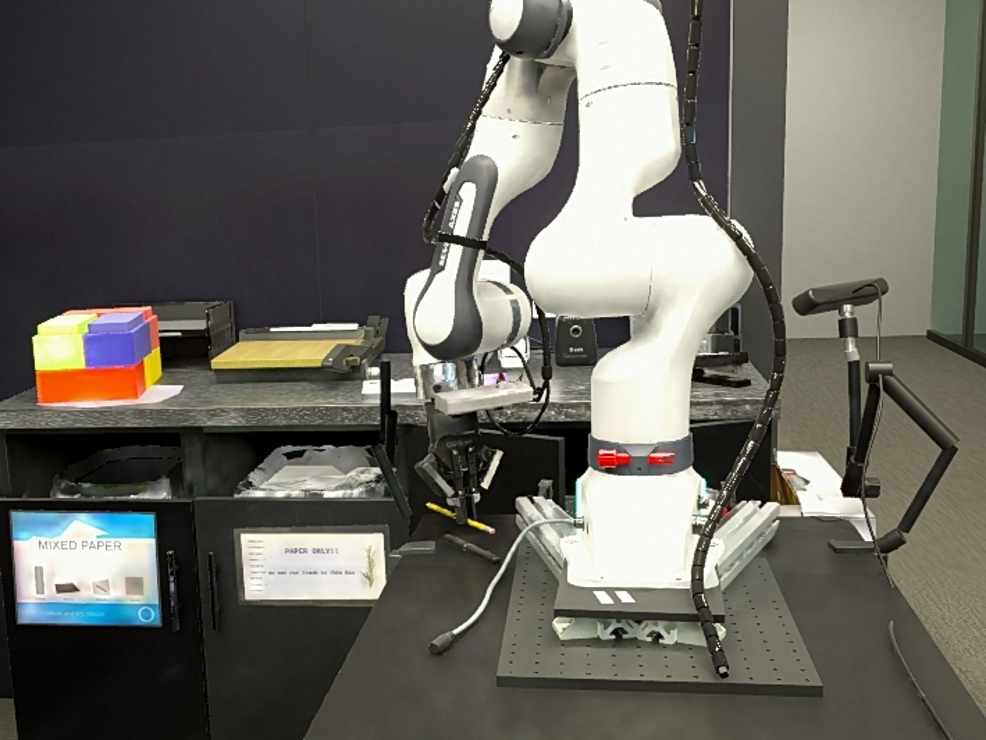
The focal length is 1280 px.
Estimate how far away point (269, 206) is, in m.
2.853
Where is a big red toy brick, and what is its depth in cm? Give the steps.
Location: (118, 380)
Edges: (37, 389), (145, 378)
Size in the image = sqrt((145 - 37)^2 + (389 - 378)^2) = 109 px
True size: about 20.8 cm
Distance = focal length * true size / size in the image = 1280 * 20.8 / 109 = 244.3 cm
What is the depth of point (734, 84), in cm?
260.8
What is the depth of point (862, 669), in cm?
126.4
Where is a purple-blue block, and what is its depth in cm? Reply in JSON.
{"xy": [110, 341], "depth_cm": 241.7}
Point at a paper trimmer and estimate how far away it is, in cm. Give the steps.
Location: (309, 344)
Edges: (222, 352), (383, 347)
Size in the image = sqrt((383 - 222)^2 + (352 - 347)^2) = 161 px
True size: about 34.2 cm
Distance = focal length * true size / size in the image = 1280 * 34.2 / 161 = 271.9 cm
